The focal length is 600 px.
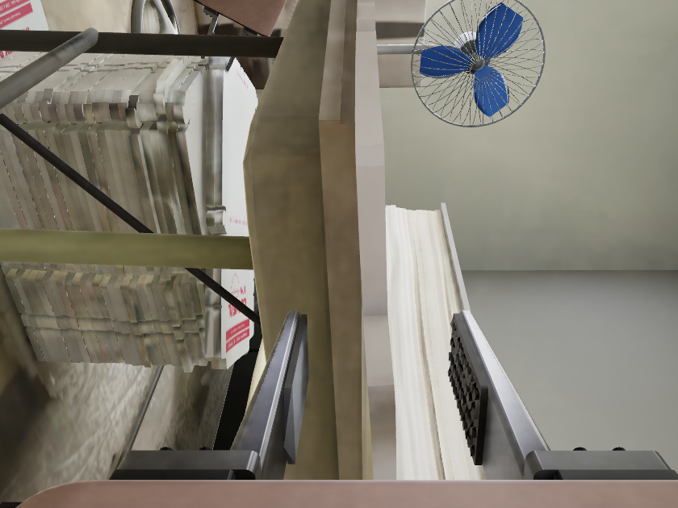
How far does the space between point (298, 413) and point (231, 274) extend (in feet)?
3.690

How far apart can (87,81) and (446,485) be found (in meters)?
1.178

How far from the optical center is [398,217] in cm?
99.9

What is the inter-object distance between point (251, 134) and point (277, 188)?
3.3 cm

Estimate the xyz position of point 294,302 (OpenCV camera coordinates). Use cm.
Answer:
(-2.4, 2.7, 33.0)

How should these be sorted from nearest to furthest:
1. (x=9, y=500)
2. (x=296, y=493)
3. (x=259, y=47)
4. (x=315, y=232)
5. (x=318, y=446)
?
(x=296, y=493) < (x=315, y=232) < (x=318, y=446) < (x=259, y=47) < (x=9, y=500)

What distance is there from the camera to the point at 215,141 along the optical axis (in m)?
1.168

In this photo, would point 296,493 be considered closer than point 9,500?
Yes

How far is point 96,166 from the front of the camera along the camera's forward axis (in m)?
1.104

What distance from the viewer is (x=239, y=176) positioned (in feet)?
4.390

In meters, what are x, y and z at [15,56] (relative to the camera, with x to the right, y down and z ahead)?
(-0.673, -0.411, 1.293)

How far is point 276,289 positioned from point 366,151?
7.03 inches

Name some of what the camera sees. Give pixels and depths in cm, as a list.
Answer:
- stand fan [445,56]: 204.1 cm

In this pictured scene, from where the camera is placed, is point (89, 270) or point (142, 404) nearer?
point (89, 270)

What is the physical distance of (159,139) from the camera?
3.515 ft

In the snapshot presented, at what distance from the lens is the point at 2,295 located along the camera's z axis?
50.18 inches

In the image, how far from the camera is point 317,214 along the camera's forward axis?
0.300 m

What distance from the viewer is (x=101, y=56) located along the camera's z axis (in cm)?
127.2
